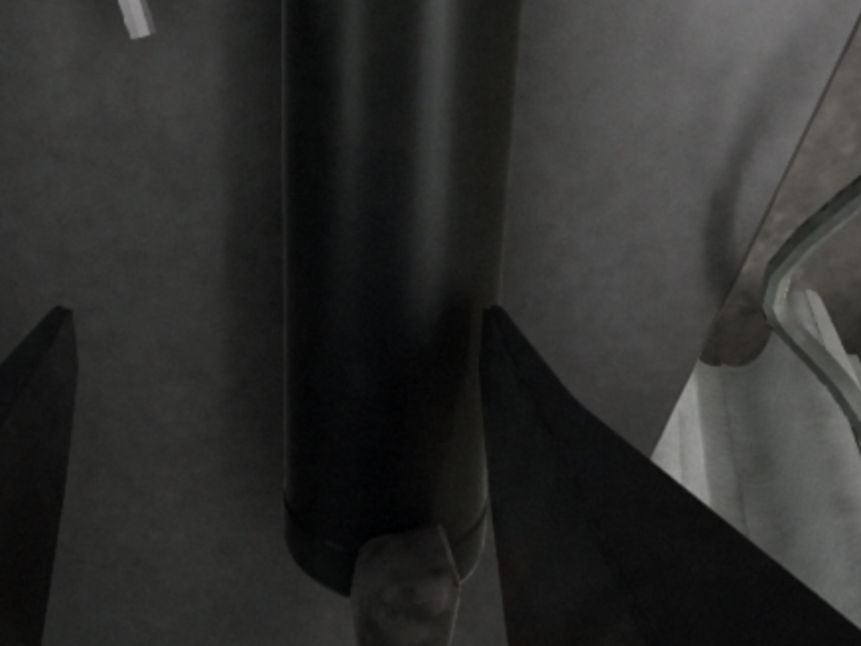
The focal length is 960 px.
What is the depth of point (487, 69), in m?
0.144
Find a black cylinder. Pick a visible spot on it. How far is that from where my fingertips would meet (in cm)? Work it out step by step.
Where the fingertips would meet: pixel (278, 339), depth ≈ 15.2 cm
Black cylinder: pixel (363, 509), depth ≈ 16.9 cm
Forward = object depth − fingertip depth = 16.9 − 15.2 = 1.7 cm
Right of the fingertips ≈ 1.4 cm
Down from the fingertips ≈ 3.2 cm
Distance = √(forward² + right² + down²) = √(1.7² + 1.4² + 3.2²) = 3.9 cm
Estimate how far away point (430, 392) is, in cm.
16.0
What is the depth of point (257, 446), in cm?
21.3
